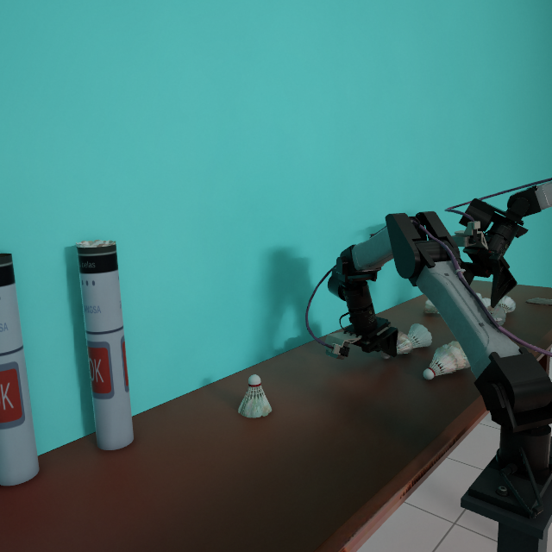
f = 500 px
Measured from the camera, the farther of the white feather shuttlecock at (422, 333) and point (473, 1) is point (473, 1).
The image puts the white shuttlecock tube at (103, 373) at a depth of 0.80 m.
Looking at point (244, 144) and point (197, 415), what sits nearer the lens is point (197, 415).
